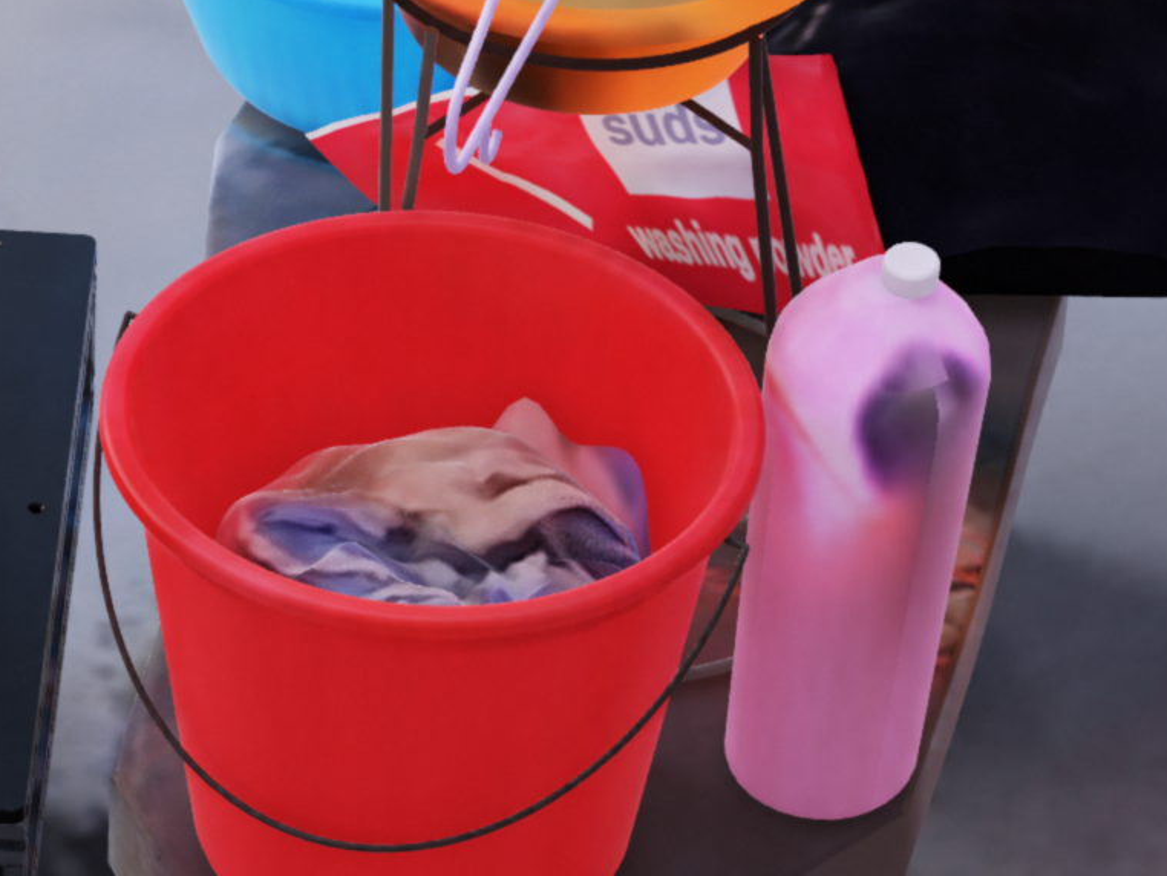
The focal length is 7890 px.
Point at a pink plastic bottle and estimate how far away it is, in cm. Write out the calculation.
Position in the image: (806, 726)
Edge pixels: (749, 517), (955, 557)
Size in the image = √((955 − 749)² + (557 − 517)²) = 210 px
True size ≈ 11.0 cm
Depth = focal length × true size ÷ size in the image = 7890 × 11.0 ÷ 210 = 413.3 cm
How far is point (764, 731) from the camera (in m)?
4.181
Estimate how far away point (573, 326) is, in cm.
414.6
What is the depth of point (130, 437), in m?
3.993
